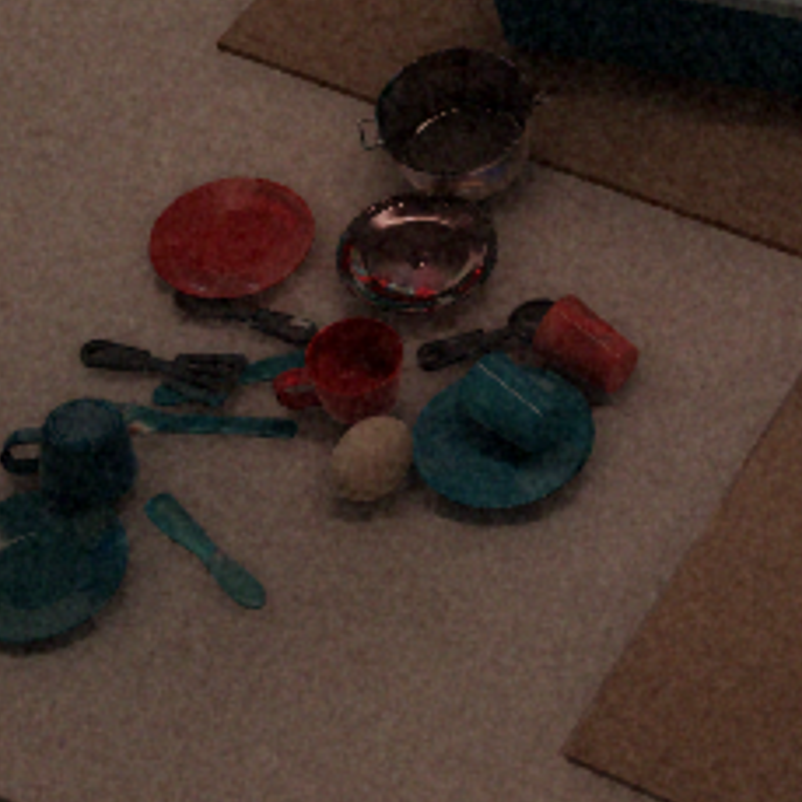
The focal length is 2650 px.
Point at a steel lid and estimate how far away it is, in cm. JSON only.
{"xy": [439, 232], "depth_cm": 166.9}
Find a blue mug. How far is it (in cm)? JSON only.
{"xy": [75, 439], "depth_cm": 151.2}
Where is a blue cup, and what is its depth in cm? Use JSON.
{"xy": [502, 401], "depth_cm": 153.2}
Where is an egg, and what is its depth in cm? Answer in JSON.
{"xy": [372, 450], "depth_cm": 151.3}
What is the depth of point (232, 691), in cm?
144.7
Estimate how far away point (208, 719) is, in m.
1.44
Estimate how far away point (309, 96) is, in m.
1.78
